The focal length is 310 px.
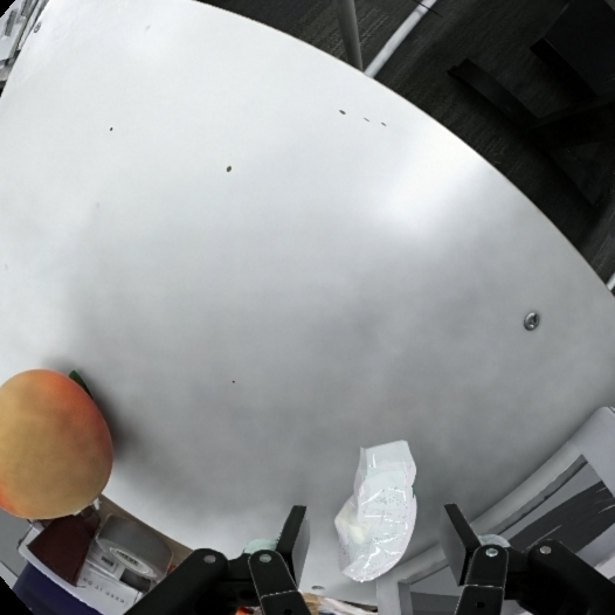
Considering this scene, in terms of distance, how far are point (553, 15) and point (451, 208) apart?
128.7cm

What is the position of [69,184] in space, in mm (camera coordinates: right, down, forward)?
(-108, -52, 105)

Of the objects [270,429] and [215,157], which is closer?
[215,157]

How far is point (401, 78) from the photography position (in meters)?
0.69

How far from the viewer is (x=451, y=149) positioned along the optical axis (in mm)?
82

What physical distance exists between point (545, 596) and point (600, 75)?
1.15 m

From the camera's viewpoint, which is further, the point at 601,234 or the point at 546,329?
the point at 601,234

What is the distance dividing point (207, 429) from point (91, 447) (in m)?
0.06

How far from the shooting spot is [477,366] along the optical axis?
0.10 meters

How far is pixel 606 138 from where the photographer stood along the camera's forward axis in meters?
0.38

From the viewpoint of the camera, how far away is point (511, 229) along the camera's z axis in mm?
86

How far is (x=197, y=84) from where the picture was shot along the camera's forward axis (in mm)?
87

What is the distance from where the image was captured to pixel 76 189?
106 millimetres

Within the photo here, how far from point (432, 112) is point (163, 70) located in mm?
869

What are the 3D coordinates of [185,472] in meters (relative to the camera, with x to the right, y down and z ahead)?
(-0.069, 0.088, 0.146)

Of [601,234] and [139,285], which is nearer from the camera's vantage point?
[139,285]

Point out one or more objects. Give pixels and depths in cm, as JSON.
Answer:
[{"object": "dark red cup", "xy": [89, 518], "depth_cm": 32.8}, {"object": "peach", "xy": [52, 471], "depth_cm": 9.0}, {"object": "grey duct tape roll", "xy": [150, 554], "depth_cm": 29.6}]

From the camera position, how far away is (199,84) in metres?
0.09
